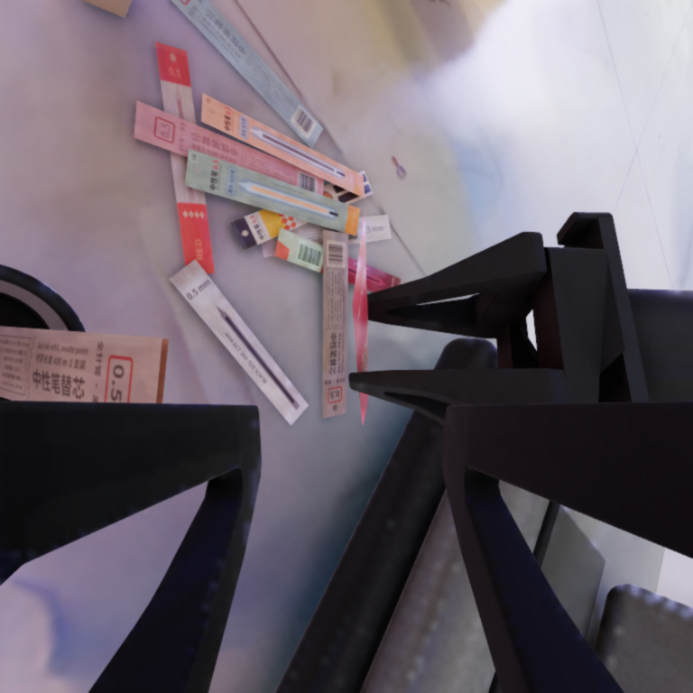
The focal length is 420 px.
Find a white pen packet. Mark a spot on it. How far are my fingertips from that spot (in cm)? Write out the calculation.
Where the fingertips would meet: pixel (352, 438), depth ≈ 8.4 cm
White pen packet: pixel (205, 300), depth ≈ 34.6 cm
Forward = object depth - fingertip depth = 34.6 - 8.4 = 26.2 cm
Right of the fingertips ≈ -11.7 cm
Down from the fingertips ≈ -5.6 cm
Distance = √(forward² + right² + down²) = √(26.2² + (-11.7)² + (-5.6)²) = 29.2 cm
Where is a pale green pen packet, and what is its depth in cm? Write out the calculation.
Location: (333, 214)
Edges: (186, 166), (357, 226)
Apparent span = √((357 - 186)² + (226 - 166)²) = 181 px
Physical span ≈ 17.3 cm
Depth = focal length × physical span / apparent span = 420 × 17.3 / 181 = 40.1 cm
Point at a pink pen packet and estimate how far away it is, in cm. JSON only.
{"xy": [156, 130], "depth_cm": 31.6}
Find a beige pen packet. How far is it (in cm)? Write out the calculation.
Location: (333, 246)
Edges: (334, 415), (335, 232)
Apparent span = √((335 - 334)² + (415 - 232)²) = 183 px
Physical span ≈ 18.9 cm
Depth = focal length × physical span / apparent span = 420 × 18.9 / 183 = 43.4 cm
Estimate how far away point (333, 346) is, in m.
0.431
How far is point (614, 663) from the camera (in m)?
0.362
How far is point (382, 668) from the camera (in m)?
0.319
